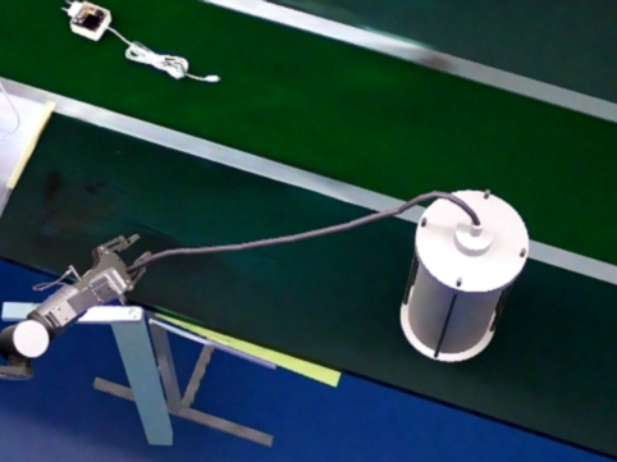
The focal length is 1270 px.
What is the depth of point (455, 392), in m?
2.21
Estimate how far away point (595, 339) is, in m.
2.25
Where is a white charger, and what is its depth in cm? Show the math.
Position in the image: (83, 18)
Opposite edges: (61, 8), (107, 27)
Span in pixels = √((107 - 61)² + (27 - 8)²) = 50 px
Actual span ≈ 10.2 cm
Distance = focal length × actual span / span in pixels = 1270 × 10.2 / 50 = 259.1 cm
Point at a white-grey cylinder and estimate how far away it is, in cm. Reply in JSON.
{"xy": [448, 315], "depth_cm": 204.6}
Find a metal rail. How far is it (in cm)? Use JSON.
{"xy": [40, 95], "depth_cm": 241.6}
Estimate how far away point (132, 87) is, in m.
2.44
